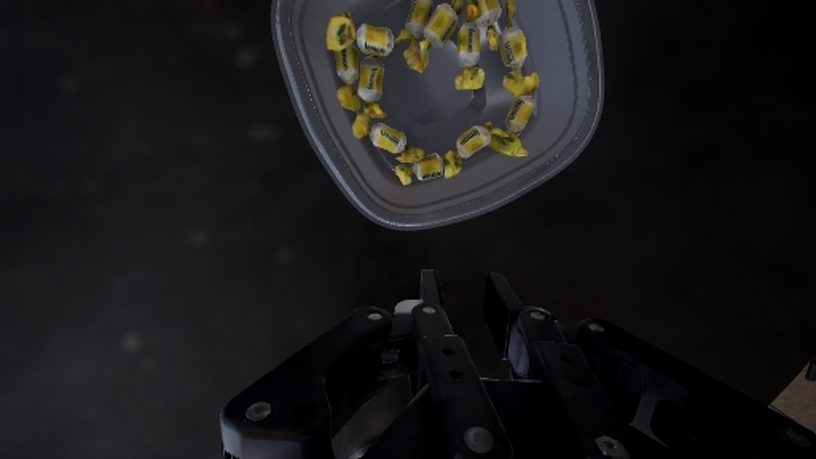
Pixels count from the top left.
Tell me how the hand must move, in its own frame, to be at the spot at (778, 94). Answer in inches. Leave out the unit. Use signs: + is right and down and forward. 9.7, -3.9, 4.7
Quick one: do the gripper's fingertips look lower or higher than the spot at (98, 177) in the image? lower
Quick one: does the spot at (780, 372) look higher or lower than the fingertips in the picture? lower
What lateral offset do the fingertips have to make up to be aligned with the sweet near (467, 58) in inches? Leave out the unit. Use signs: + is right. 0.6
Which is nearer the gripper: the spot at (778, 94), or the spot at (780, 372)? spot at (778, 94)
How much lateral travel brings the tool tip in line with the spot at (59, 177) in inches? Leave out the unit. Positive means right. -11.1
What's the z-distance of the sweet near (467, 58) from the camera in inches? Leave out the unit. 9.2
